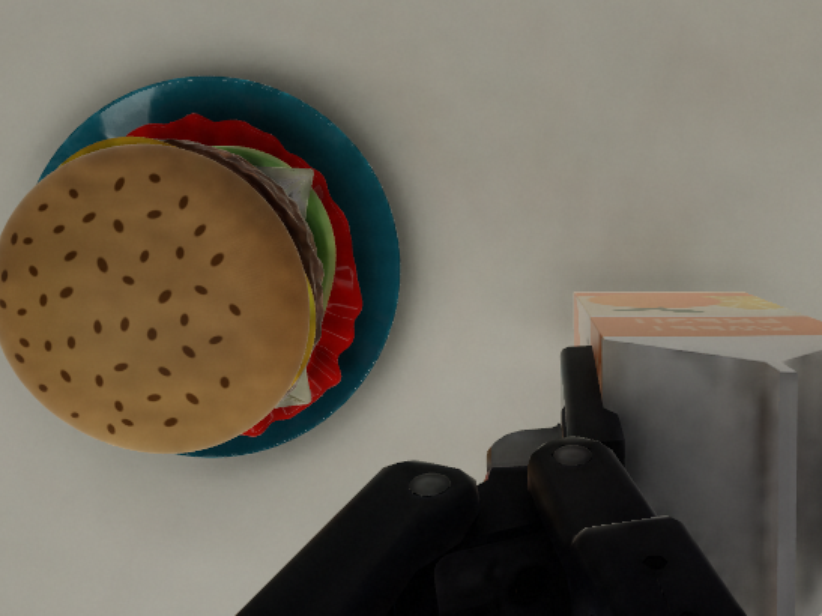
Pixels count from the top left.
For the fingers to line up with the toy burger at (131, 260), the hand should shift 0.108 m to the left.
The z-distance from the camera to the toy burger at (131, 260) is 0.185 m.
